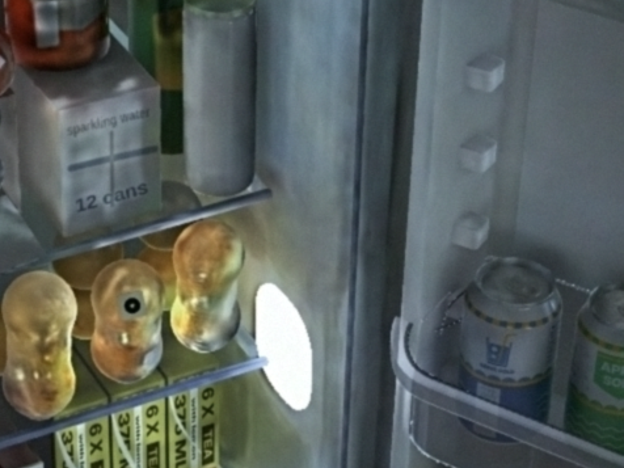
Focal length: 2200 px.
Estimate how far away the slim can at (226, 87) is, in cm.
165.8
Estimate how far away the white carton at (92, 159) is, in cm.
168.8
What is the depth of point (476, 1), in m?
1.39
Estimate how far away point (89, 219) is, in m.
1.66
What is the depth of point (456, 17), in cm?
137.5
